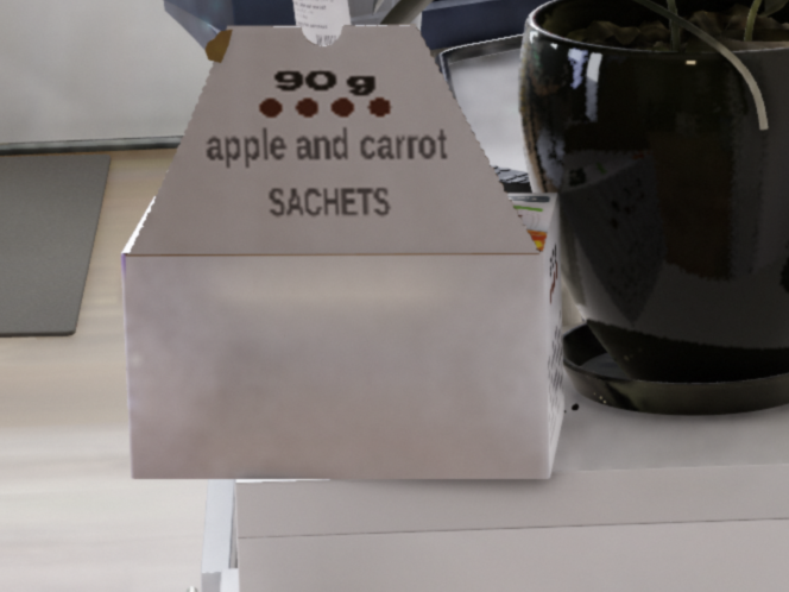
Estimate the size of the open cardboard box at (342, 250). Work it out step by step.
Actual size ~ 27.3 cm
Edges: (342, 25), (342, 479)
Apparent size = 479 - 25 = 454 px
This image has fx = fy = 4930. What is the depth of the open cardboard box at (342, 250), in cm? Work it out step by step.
Distance from the camera = focal length * actual size / apparent size = 4930 * 27.3 / 454 = 296.5 cm
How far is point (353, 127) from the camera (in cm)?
284.1
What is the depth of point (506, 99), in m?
3.85
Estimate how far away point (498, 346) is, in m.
2.86
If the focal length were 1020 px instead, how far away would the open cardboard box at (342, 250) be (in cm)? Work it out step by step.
Distance from the camera = focal length * actual size / apparent size = 1020 * 27.3 / 454 = 61.3 cm
